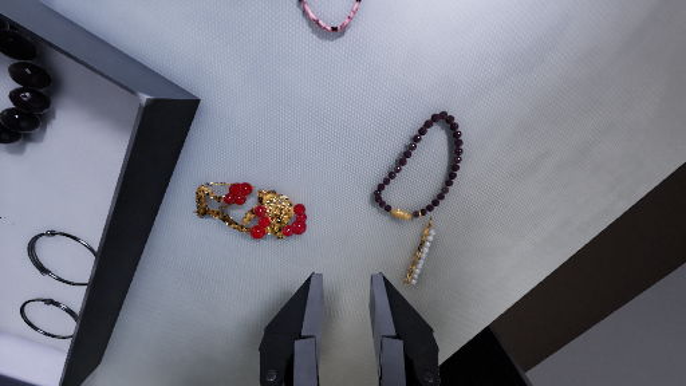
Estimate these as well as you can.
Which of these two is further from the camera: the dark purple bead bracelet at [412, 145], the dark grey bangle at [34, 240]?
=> the dark grey bangle
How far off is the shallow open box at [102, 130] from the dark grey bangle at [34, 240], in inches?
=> Approximately 4.7 inches.
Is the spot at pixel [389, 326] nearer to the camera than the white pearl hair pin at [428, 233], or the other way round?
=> That would be the spot at pixel [389, 326].
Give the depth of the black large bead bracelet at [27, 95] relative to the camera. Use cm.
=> The camera is 13.0 centimeters from the black large bead bracelet at [27, 95].
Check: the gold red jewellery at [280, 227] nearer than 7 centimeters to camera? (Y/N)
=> N
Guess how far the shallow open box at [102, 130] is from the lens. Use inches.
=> It's roughly 5.8 inches from the lens.
